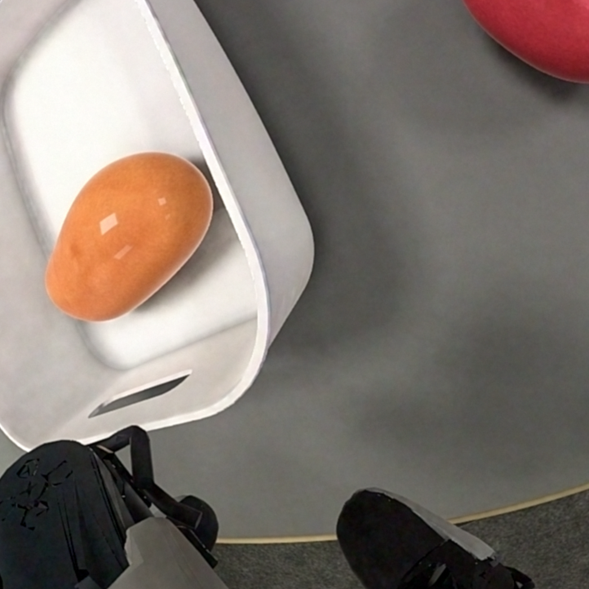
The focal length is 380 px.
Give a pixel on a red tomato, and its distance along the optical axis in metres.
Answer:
(511, 6), 0.084 metres

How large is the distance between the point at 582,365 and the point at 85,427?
0.247 meters

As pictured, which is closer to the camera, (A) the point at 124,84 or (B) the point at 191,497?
(B) the point at 191,497

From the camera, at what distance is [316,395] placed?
20.2cm

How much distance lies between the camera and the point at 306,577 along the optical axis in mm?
1346

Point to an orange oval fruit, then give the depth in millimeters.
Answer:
(137,240), 147 millimeters

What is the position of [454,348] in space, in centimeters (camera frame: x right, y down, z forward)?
(7.9, 2.5, 17.3)

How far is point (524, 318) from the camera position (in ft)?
0.522

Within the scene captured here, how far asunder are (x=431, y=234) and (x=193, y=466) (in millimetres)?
219

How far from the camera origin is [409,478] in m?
0.198

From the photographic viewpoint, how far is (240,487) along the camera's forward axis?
23.8 cm

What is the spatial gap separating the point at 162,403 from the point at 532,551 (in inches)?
62.43

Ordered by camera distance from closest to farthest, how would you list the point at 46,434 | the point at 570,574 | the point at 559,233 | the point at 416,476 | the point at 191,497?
the point at 191,497, the point at 559,233, the point at 46,434, the point at 416,476, the point at 570,574

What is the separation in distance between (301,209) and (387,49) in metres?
0.088

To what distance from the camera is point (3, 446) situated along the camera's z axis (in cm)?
35.6

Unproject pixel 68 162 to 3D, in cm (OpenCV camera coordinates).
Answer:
(-14.6, -9.2, 20.9)

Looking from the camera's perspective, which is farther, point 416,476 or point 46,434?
point 416,476

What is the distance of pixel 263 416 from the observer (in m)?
0.216

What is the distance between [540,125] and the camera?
0.136 metres
